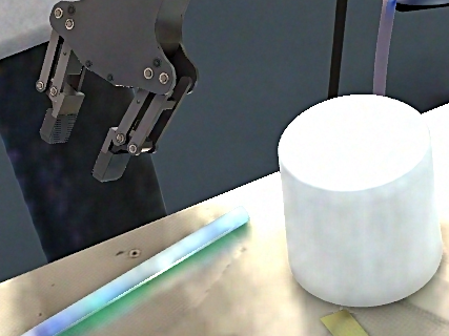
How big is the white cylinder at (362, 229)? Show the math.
True size ~ 13.5 cm
Edges: (348, 95), (371, 306)
Size in the image = sqrt((371 - 348)**2 + (306 - 95)**2) = 212 px
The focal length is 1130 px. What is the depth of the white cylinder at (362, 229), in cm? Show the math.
Depth = focal length * true size / size in the image = 1130 * 13.5 / 212 = 72.0 cm
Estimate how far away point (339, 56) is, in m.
1.97
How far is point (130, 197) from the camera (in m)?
1.04
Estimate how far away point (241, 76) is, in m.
2.39
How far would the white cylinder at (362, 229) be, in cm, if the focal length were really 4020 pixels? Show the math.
Depth = focal length * true size / size in the image = 4020 * 13.5 / 212 = 256.0 cm
